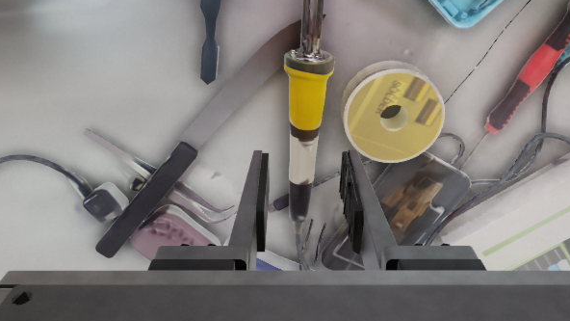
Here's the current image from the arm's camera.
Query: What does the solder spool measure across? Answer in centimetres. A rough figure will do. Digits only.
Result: 6
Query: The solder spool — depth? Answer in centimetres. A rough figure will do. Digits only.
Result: 30
